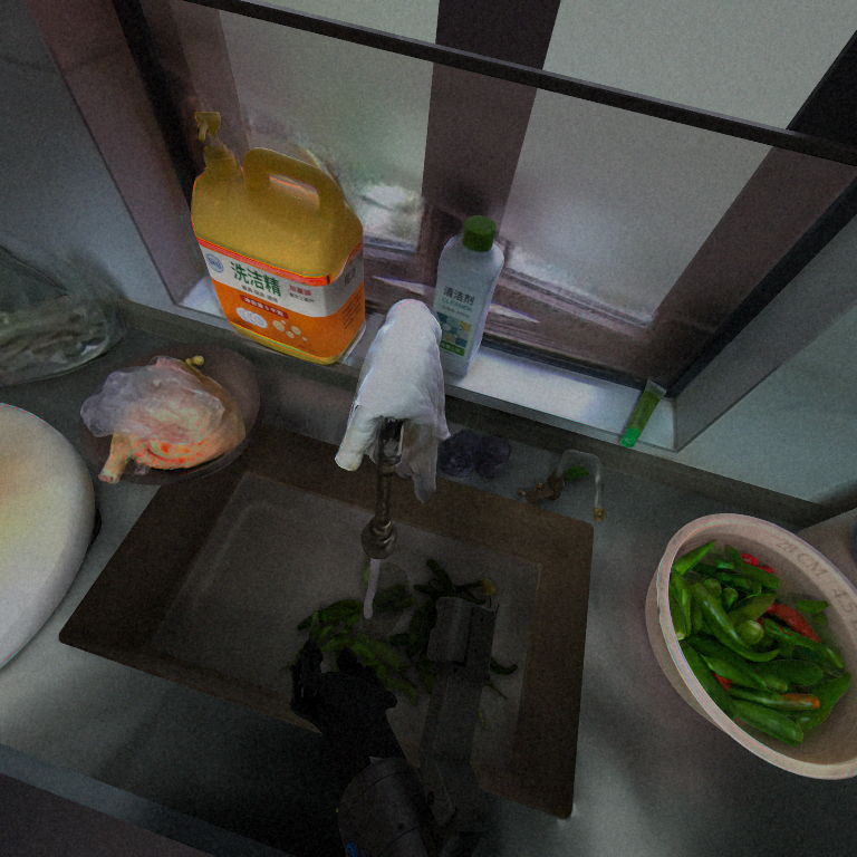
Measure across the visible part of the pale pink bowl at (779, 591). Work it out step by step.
True size ≈ 27.4 cm
Edge pixels: (750, 516), (750, 750)
Apparent size = 750 - 516 = 234 px
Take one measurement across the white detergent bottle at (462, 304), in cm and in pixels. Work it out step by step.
True size ≈ 7.9 cm
Edge pixels: (434, 296), (487, 311)
Apparent size = √((487 - 434)² + (311 - 296)²) = 55 px
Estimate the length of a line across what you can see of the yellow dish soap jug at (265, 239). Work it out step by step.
True size ≈ 20.6 cm
Edge pixels: (198, 242), (362, 237)
Apparent size = √((362 - 198)² + (242 - 237)²) = 164 px
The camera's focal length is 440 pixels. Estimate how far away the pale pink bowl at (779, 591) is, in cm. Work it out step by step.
Depth = focal length · true size / apparent size = 440 · 27.4 / 234 = 51.5 cm
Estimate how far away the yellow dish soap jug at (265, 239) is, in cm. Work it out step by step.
Depth = focal length · true size / apparent size = 440 · 20.6 / 164 = 55.3 cm
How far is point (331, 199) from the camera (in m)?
0.499
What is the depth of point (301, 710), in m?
0.339
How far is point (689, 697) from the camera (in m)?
0.510
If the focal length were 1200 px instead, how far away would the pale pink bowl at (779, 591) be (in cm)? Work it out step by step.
Depth = focal length · true size / apparent size = 1200 · 27.4 / 234 = 140.5 cm
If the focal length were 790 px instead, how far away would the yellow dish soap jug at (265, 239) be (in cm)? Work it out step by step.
Depth = focal length · true size / apparent size = 790 · 20.6 / 164 = 99.2 cm
